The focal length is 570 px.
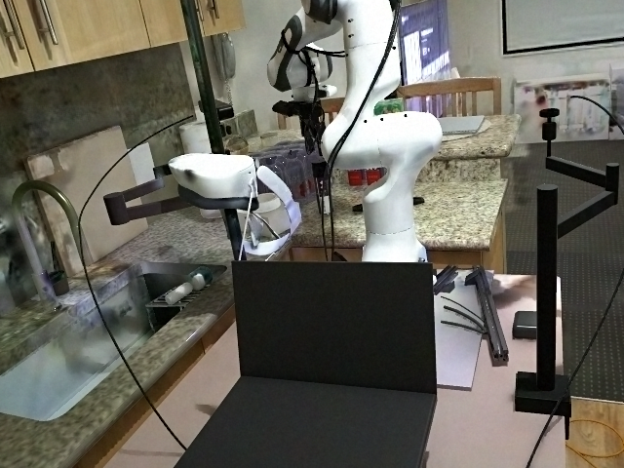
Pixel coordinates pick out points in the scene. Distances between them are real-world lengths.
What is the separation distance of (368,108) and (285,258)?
0.71 m

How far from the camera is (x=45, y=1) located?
47.75 inches

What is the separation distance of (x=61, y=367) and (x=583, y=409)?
174.4 cm

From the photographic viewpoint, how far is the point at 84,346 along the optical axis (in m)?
1.53

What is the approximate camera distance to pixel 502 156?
6.027ft

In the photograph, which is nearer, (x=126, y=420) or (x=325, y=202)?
(x=126, y=420)

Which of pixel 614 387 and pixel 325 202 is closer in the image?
pixel 325 202

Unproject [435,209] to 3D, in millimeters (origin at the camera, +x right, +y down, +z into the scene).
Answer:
(375, -76, 1731)

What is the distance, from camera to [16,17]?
1.19 metres

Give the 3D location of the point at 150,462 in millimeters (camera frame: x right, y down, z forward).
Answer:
(-271, 384, 957)

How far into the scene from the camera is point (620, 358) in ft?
7.46

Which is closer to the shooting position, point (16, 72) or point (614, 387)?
point (16, 72)

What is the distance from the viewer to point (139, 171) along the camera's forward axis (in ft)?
6.43

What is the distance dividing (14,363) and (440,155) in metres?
1.39

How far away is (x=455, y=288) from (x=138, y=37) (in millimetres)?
1052

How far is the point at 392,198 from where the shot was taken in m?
1.21

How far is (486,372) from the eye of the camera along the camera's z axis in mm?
1039
